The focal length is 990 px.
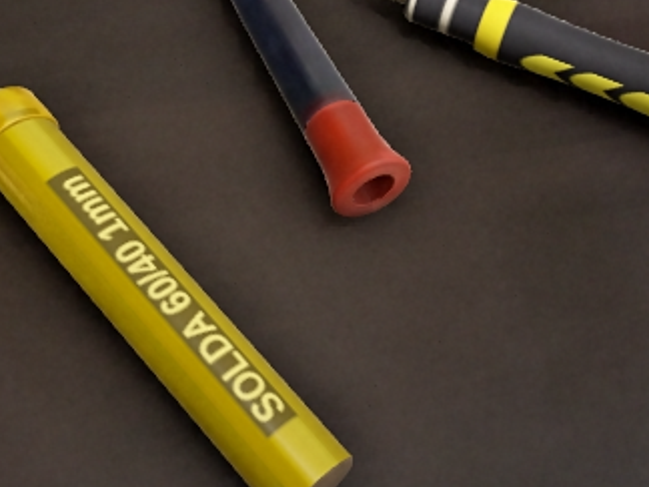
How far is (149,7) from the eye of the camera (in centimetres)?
21.3

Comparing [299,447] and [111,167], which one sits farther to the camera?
[111,167]

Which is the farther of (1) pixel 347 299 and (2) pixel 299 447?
(1) pixel 347 299

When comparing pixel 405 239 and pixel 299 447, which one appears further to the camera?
pixel 405 239

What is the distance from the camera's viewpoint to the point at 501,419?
6.80 inches

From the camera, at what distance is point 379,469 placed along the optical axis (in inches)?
6.63

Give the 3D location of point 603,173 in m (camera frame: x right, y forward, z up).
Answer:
(0.057, 0.197, 0.014)

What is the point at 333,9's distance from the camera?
0.21m

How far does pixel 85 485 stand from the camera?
16.6cm

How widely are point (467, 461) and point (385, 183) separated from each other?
53 mm

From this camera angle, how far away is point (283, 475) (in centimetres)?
15.3

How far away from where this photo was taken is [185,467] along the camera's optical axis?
168 mm

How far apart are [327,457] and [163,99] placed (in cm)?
8.4

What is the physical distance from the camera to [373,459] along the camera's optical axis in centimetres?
16.9

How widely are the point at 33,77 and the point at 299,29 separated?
54 mm

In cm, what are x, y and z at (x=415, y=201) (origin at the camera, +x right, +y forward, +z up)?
(1.8, 19.3, 0.8)

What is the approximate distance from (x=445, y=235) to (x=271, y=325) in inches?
1.48
